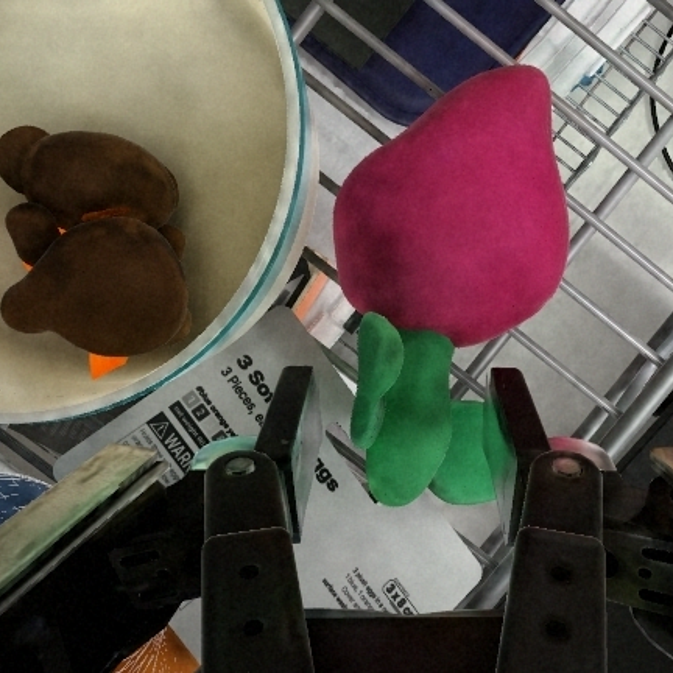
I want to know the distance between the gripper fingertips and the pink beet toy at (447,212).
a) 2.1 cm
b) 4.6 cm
b)
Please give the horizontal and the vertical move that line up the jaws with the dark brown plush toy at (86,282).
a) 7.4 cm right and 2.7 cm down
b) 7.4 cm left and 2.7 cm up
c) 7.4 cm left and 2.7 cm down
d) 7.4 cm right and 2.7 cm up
b)
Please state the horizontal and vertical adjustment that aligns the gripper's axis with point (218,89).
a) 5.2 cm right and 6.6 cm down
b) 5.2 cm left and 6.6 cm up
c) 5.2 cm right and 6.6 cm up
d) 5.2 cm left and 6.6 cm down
b)
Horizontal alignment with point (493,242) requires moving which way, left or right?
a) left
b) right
b)
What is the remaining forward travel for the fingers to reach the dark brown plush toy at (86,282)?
0.9 cm
